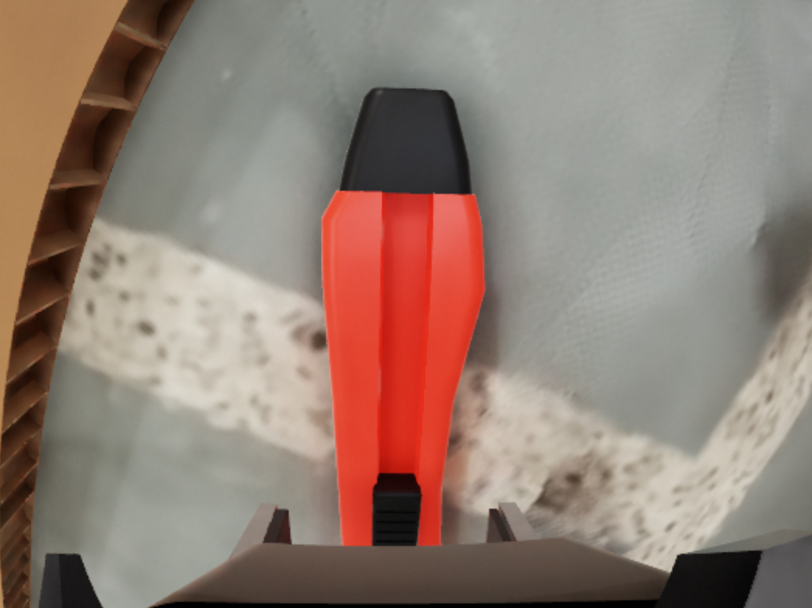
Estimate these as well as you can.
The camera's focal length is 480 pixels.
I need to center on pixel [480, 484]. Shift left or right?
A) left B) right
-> B)
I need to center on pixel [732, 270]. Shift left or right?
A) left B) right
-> B)
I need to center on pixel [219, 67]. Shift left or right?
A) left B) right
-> A)
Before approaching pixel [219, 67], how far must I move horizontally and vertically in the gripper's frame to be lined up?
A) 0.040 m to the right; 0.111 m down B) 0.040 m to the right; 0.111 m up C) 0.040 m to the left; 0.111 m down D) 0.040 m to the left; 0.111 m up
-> D)
